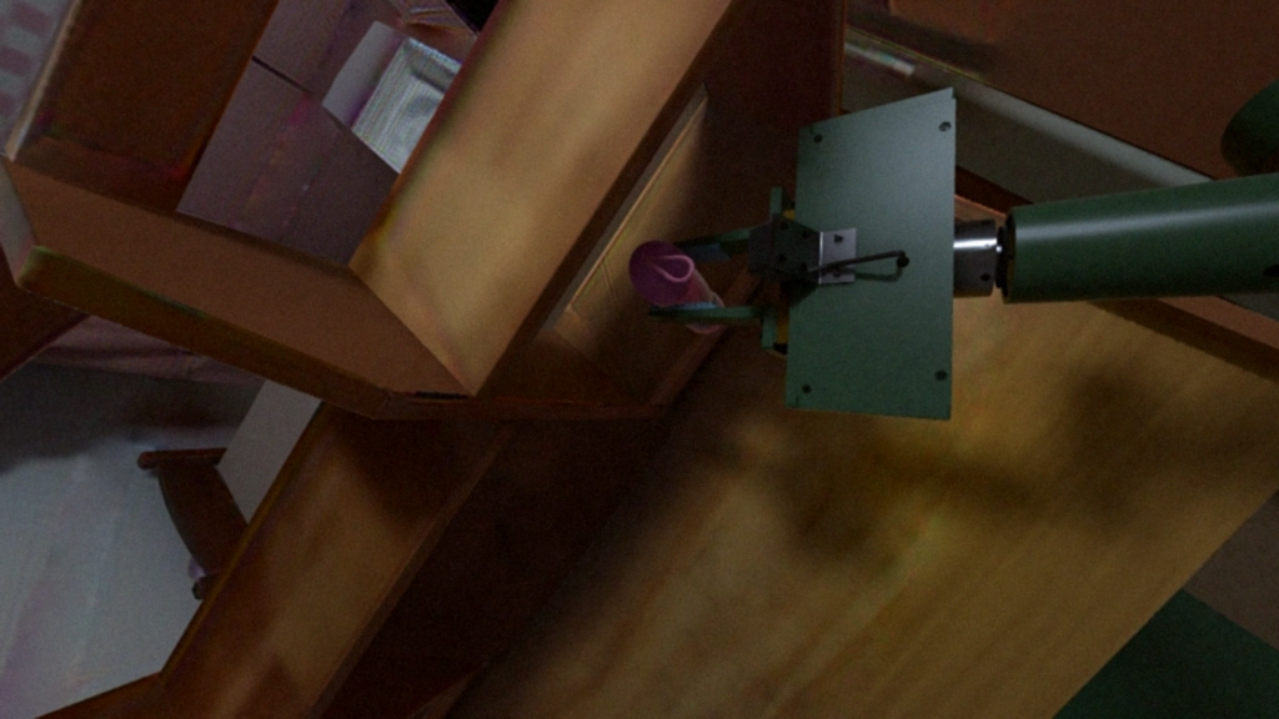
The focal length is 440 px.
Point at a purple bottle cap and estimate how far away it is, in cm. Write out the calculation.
Location: (656, 261)
Opposite edges: (637, 248), (681, 293)
Apparent size = √((681 − 637)² + (293 − 248)²) = 63 px
Actual size ≈ 3.8 cm
Depth = focal length × actual size ÷ apparent size = 440 × 3.8 ÷ 63 = 26.5 cm
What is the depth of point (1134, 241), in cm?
16.5
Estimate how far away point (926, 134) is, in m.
0.207
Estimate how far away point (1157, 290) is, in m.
0.170
